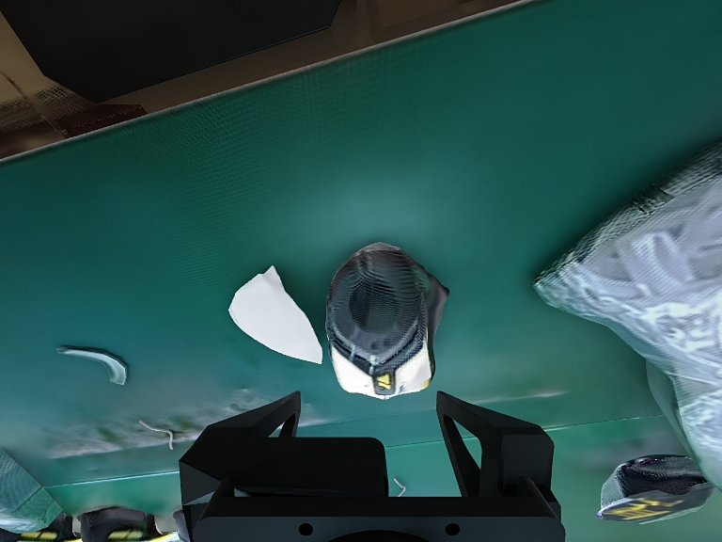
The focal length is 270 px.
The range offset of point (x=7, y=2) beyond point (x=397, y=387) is 11 inches.
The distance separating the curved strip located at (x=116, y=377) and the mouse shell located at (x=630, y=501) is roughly 18 inches.
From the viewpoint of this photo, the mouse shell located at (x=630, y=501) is 10 inches away.
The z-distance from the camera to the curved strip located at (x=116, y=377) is 8 inches.
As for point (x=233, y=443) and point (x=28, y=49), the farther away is point (x=28, y=49).
